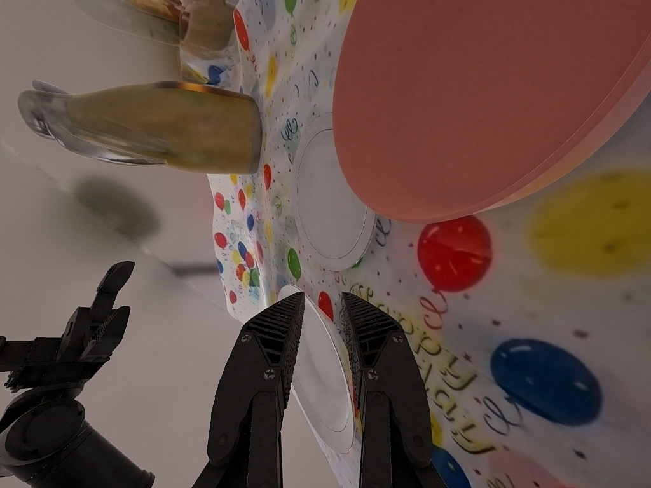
Does aligning the hand with the gold bottle-shaped container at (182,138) involve moving right?
[A] No
[B] Yes
Answer:
[A]
What planar move lines the claw up with the point at (334,215), no forward motion?
[A] right: 1.1 centimetres / up: 4.0 centimetres
[B] right: 1.1 centimetres / down: 4.0 centimetres
Answer:
[A]
Along the gripper's forward direction, how far do the fingertips have left to the point at (374,79)?
[A] 1.8 centimetres
[B] 3.0 centimetres
Answer:
[A]
What advance is still needed to bring the fingertips level with the point at (334,215)?
[A] 28.7 centimetres
[B] 15.2 centimetres
[C] 8.0 centimetres
Answer:
[C]
How far is it, along the gripper's heading, from the fingertips to the gold bottle-shaped container?
[A] 11.9 centimetres
[B] 6.7 centimetres
[C] 20.9 centimetres
Answer:
[C]
wrist view, fingers at the gold bottle-shaped container, up or down?
[A] up
[B] down
Answer:
[A]
Given the gripper's current pointing direction, how far ahead of the fingertips is the point at (428,8)?
Answer:
0.7 centimetres.
